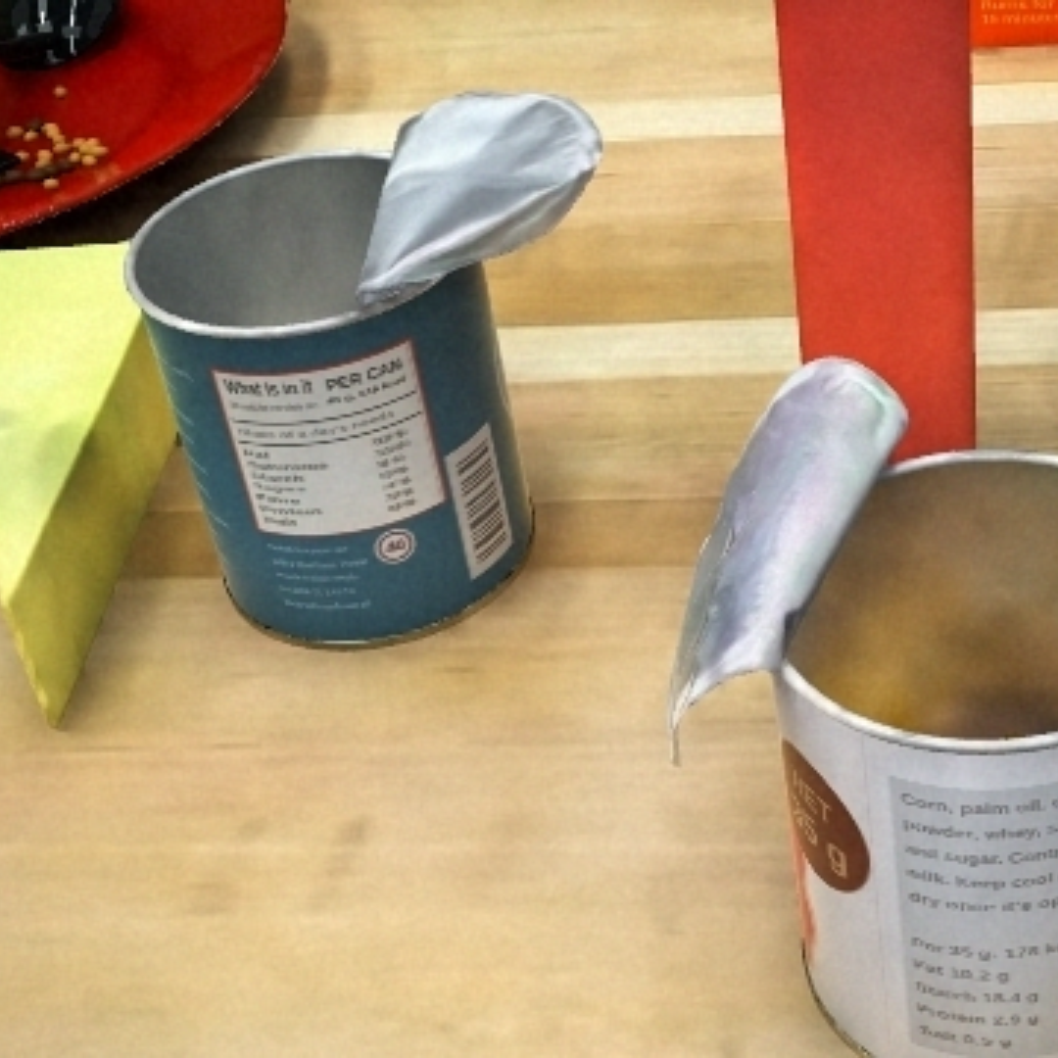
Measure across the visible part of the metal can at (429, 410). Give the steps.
Real size ≈ 10.9 cm
Endpoints: (343, 150), (493, 602)
Apparent size = √((493 - 343)² + (602 - 150)²) = 476 px
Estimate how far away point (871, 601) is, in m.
0.391
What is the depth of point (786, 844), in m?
0.428
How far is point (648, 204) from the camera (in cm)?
63.3
